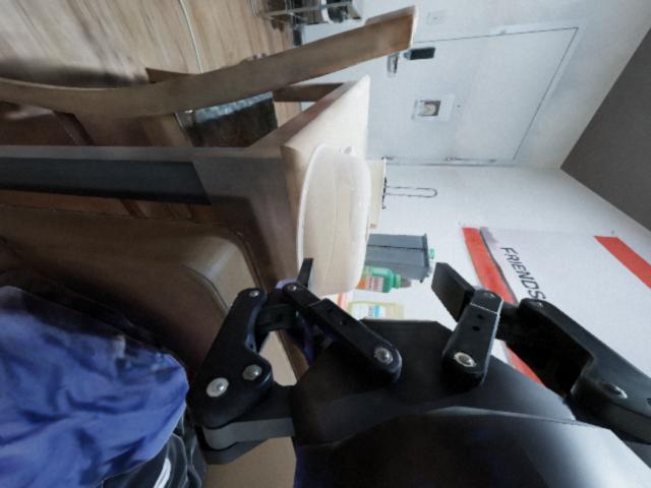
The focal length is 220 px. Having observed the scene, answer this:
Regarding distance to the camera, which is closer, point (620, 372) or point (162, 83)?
point (620, 372)

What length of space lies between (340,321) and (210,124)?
0.547 metres

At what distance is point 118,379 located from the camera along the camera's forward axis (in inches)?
8.92

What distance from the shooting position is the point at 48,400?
0.199 m

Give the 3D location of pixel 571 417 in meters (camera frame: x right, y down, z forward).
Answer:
(0.068, 0.048, 0.060)

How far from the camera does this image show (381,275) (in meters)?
0.864

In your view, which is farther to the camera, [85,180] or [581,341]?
[85,180]

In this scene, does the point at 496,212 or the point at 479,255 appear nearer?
the point at 479,255

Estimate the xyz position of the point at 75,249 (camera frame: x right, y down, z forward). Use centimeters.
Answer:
(-27.1, 0.6, 23.8)

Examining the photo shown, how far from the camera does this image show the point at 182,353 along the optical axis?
0.380 m

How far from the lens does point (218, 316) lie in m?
0.253

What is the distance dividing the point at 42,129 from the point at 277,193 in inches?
30.24

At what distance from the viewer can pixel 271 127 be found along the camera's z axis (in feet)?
2.401

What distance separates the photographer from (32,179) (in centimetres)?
34.3

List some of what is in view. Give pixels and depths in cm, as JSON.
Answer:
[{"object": "wooden chair", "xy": [197, 117], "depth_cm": 45.0}, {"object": "plastic dome lid", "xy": [347, 230], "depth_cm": 21.1}]

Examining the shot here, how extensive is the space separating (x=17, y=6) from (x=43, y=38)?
5.4 centimetres

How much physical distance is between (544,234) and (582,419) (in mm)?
1898

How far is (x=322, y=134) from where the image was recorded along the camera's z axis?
0.269 m
